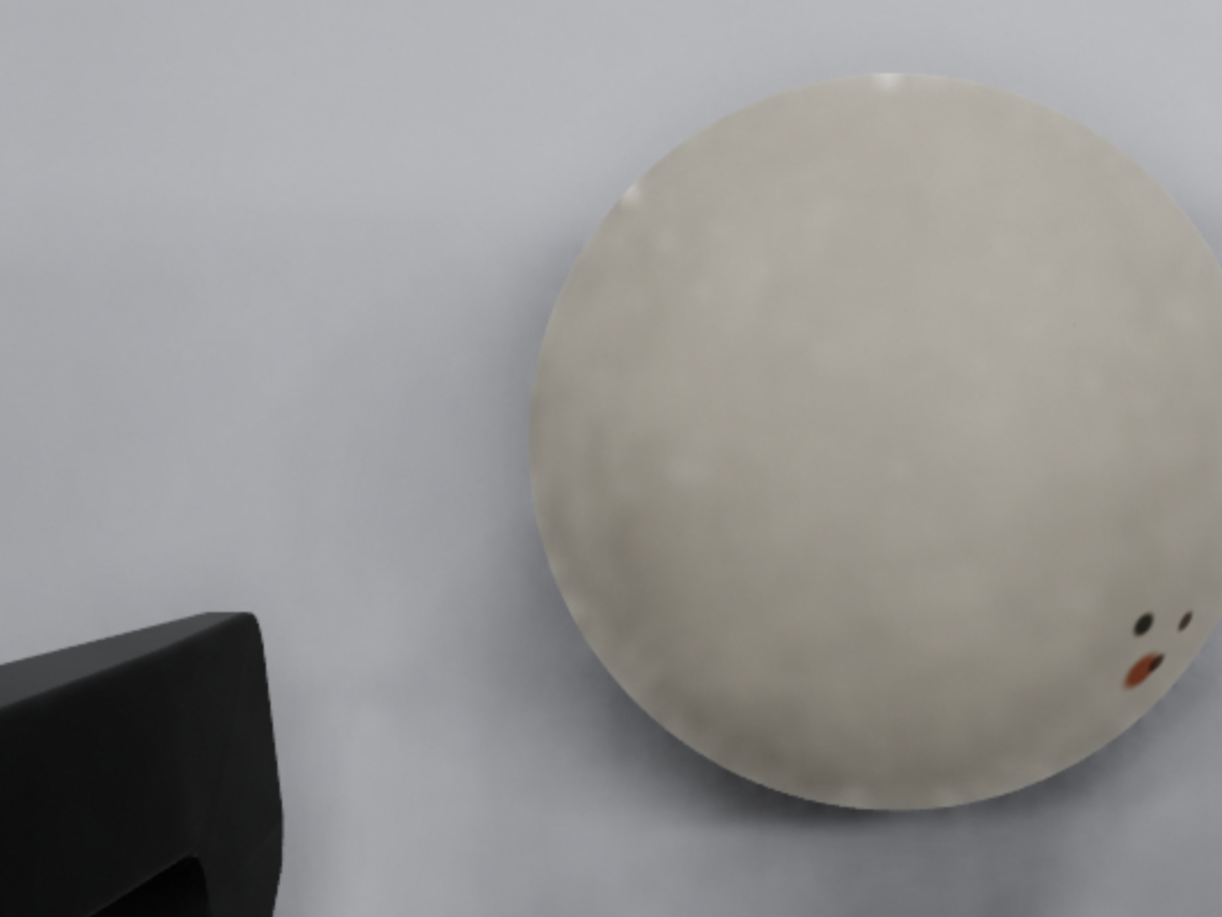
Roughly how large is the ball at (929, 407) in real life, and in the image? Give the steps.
Physical span ≈ 3.8 cm
Endpoints: (636, 701), (1156, 181)
Span in the image = √((1156 − 636)² + (701 − 181)²) = 735 px
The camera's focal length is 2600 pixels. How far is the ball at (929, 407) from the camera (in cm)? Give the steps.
Depth = focal length × physical span ÷ span in the image = 2600 × 3.8 ÷ 735 = 13.4 cm
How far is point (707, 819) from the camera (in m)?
0.155
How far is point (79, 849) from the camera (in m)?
0.103
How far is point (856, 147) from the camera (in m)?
0.128
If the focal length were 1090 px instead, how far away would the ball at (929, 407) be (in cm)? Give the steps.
Depth = focal length × physical span ÷ span in the image = 1090 × 3.8 ÷ 735 = 5.6 cm
